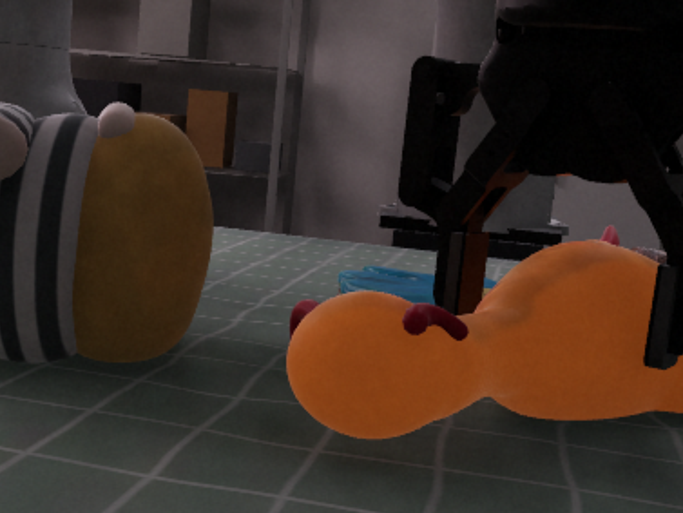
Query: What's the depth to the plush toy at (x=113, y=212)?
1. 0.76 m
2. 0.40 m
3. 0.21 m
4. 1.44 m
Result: 2
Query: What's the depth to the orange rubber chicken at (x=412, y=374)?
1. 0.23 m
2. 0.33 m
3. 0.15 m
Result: 2
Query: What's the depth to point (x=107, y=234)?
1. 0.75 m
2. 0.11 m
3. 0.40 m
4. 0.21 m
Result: 3
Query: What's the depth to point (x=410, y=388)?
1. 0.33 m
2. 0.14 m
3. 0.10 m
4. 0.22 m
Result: 1
